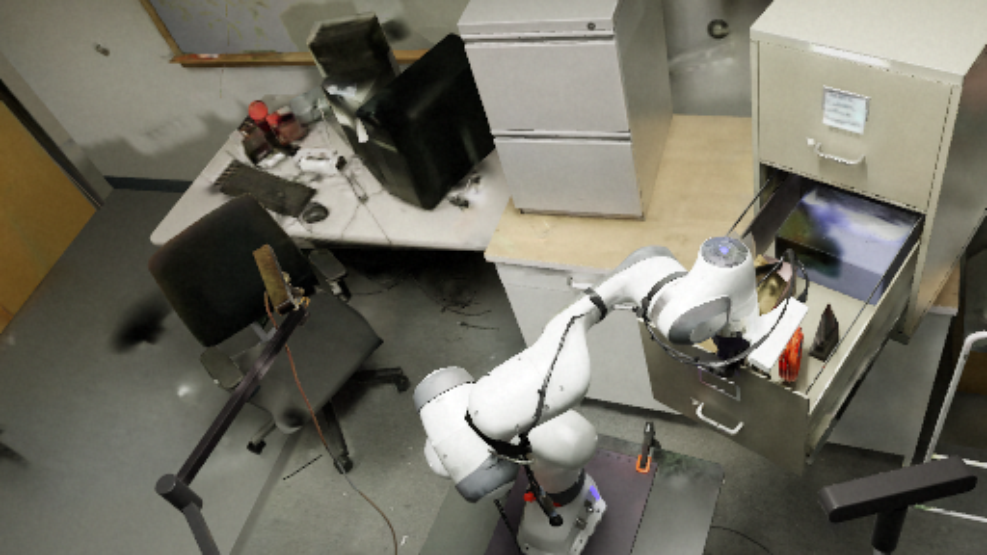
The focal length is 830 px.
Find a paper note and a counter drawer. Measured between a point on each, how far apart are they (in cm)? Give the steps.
Paper note: pixel (835, 106), depth ≈ 154.6 cm
Counter drawer: pixel (542, 278), depth ≈ 244.5 cm
Difference in the image plane ≈ 59.0 cm
Depth difference = 244.5 - 154.6 = 89.9 cm
Distance = sqrt(difference in the image plane^2 + depth difference^2) = sqrt(59.0^2 + 89.9^2) = 107.5 cm
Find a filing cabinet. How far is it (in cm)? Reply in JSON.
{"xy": [567, 95], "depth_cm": 204.5}
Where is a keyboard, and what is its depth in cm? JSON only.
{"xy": [292, 207], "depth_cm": 301.4}
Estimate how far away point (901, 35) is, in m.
1.432
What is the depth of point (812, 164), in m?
1.693
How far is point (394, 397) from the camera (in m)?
3.280
